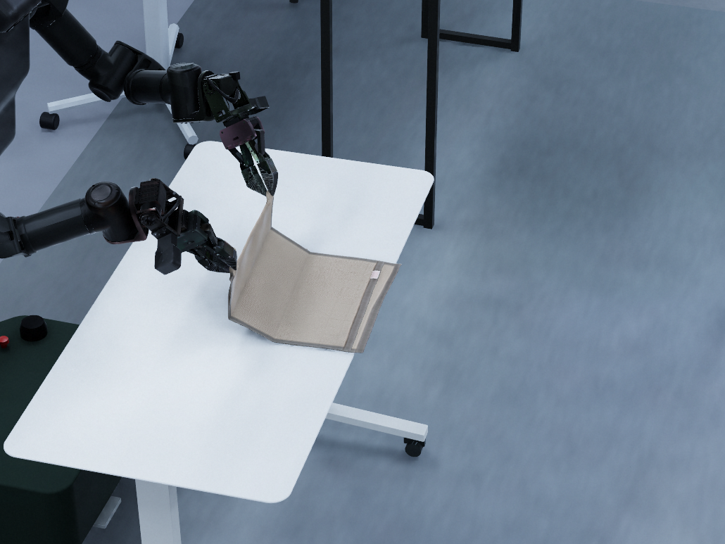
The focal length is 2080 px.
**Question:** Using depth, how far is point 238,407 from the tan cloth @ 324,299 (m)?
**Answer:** 0.40 m

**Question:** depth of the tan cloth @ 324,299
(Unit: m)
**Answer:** 4.49 m

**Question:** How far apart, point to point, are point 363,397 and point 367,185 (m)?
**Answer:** 0.82 m

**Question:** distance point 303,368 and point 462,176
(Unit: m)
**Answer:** 2.15 m

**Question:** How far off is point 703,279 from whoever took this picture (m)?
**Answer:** 5.92 m

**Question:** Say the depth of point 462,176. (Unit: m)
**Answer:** 6.36 m

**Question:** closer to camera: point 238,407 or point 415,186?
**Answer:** Point 238,407

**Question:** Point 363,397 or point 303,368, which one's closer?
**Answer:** Point 303,368

